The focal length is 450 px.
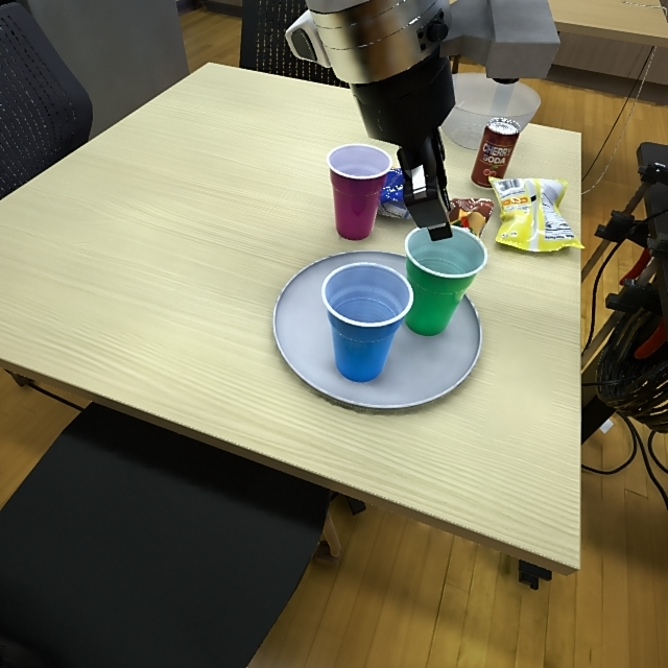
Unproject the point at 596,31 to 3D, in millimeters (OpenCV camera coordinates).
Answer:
(869, -1000, 1476)

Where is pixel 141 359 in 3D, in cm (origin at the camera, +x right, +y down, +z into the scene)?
(-23.1, 3.1, 53.5)

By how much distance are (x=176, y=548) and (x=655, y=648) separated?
104.4 cm

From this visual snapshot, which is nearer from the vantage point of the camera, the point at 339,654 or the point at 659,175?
the point at 659,175

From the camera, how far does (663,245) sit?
564 mm

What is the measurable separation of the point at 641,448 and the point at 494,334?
101.6 centimetres

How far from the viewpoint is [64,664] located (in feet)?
1.859

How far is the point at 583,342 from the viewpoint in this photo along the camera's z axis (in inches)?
60.03

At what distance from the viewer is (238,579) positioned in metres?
0.639

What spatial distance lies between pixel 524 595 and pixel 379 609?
33.7 centimetres

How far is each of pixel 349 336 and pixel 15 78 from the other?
3.503ft

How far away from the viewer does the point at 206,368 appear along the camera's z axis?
530 mm

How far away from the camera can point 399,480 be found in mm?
452

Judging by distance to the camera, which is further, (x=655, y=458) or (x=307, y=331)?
(x=655, y=458)

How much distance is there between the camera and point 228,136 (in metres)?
0.891

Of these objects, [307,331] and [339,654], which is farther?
[339,654]

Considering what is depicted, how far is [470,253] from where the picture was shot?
526mm
